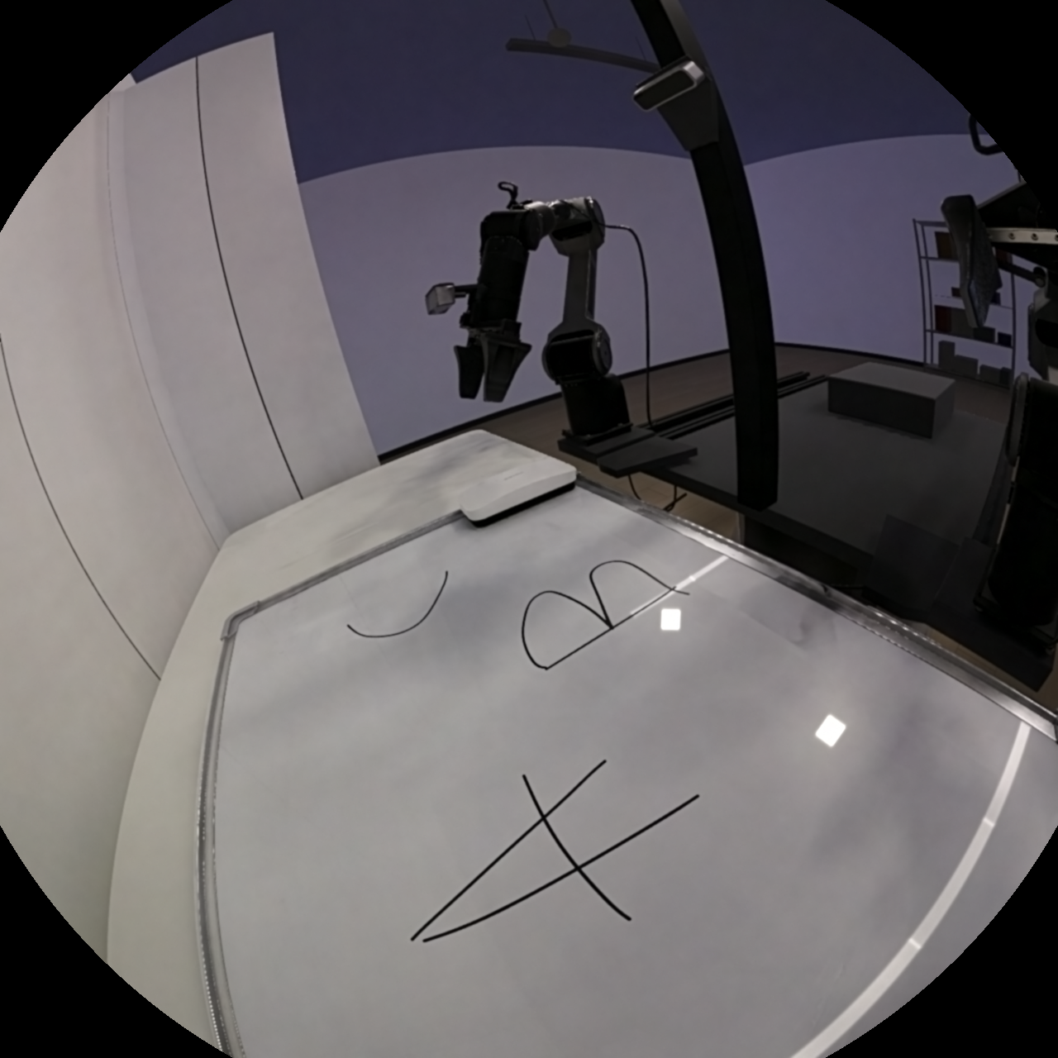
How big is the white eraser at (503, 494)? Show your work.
True size ≈ 13.1 cm
Endpoints: (463, 512), (572, 466)
Apparent size = sqrt((572 - 463)^2 + (512 - 466)^2) = 118 px
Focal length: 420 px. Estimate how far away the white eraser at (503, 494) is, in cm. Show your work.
Depth = focal length * true size / apparent size = 420 * 13.1 / 118 = 46.6 cm
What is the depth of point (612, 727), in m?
0.196
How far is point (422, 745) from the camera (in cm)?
21.0
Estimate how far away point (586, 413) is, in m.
0.610
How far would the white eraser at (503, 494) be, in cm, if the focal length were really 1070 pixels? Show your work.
Depth = focal length * true size / apparent size = 1070 * 13.1 / 118 = 118.8 cm
